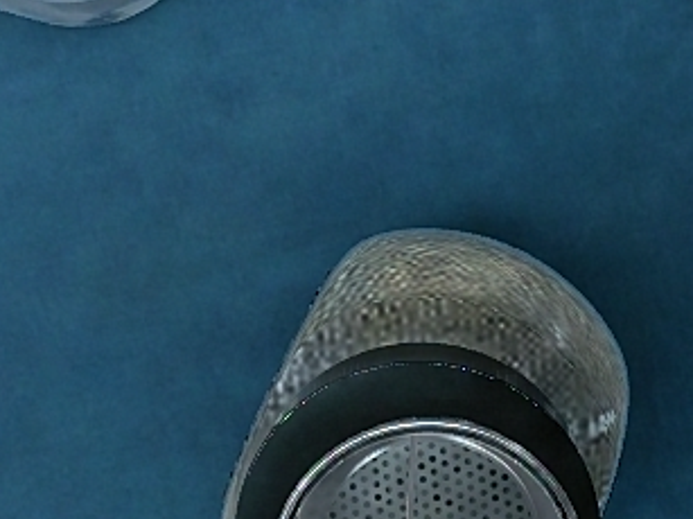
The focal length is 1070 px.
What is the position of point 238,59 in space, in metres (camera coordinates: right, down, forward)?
(-0.027, -0.051, 0.275)

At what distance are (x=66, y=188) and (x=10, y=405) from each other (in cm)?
5.9

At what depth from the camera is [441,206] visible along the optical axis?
0.28 metres

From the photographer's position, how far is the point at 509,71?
0.883ft

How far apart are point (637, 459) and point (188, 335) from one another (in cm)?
12.3

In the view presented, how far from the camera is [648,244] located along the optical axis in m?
0.27

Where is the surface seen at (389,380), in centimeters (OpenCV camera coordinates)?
(0.7, 2.0, 18.1)

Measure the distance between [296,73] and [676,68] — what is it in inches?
3.81

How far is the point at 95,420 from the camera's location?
29.0 cm

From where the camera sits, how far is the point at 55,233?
0.935 ft

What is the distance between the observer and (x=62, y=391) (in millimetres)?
289

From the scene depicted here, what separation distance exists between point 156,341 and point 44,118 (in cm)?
6.3

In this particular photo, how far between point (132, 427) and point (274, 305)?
0.05m

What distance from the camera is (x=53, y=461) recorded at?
29.2 centimetres

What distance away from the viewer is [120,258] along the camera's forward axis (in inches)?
11.18

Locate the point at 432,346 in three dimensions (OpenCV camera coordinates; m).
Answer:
(0.016, 0.016, 0.193)

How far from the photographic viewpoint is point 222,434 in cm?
28.7

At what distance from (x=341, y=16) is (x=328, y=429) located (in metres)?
0.13
